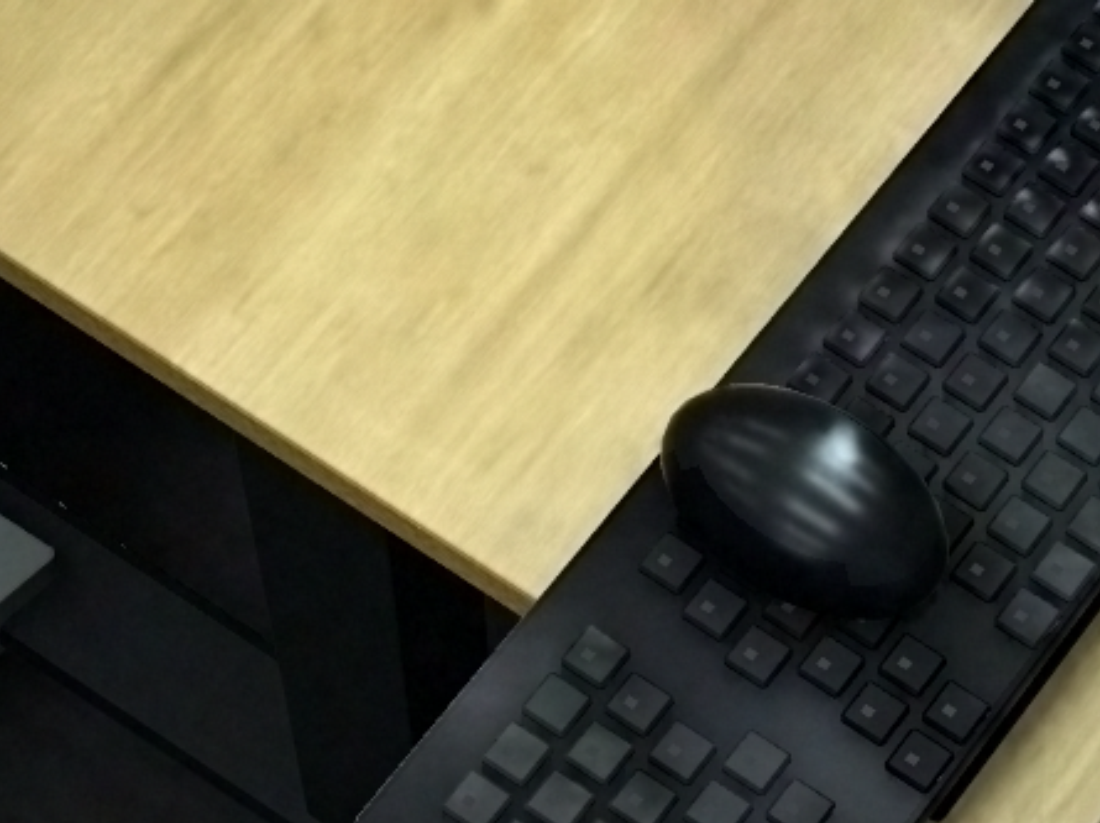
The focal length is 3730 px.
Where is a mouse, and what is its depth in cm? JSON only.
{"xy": [765, 460], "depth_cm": 108.2}
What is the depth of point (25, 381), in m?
2.03
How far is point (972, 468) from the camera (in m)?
1.12
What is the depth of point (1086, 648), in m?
1.18
